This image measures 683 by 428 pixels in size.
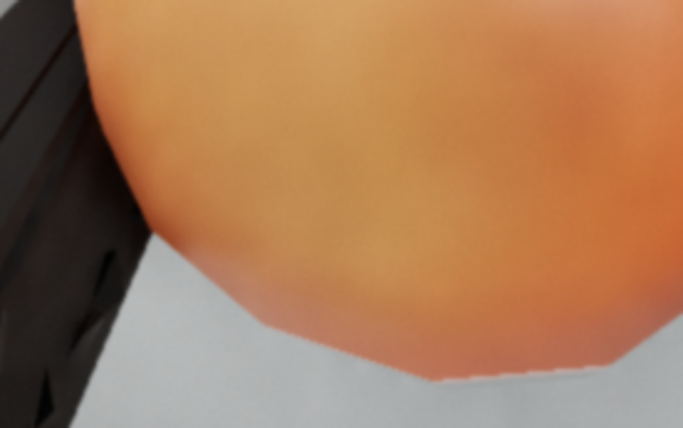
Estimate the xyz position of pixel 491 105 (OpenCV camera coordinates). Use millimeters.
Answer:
(5, -4, 40)

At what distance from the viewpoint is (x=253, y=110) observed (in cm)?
4.5

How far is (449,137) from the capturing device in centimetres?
4.1

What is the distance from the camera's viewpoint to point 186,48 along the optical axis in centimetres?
4.7

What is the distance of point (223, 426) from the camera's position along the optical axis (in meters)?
0.143

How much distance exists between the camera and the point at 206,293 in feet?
0.480

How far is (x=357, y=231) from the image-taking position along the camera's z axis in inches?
1.78

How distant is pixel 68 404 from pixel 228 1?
2.5cm

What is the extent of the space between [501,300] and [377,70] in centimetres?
1.2

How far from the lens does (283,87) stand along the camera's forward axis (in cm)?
4.3

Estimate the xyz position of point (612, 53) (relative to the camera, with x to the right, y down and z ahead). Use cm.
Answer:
(0.9, -0.5, 3.9)

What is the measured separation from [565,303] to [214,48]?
0.056 ft

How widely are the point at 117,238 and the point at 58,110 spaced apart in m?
0.010

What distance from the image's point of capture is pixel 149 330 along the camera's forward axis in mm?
147

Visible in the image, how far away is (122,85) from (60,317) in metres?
0.013

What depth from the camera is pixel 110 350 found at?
0.482ft

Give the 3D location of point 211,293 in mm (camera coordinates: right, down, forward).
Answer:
(-16, 9, 146)
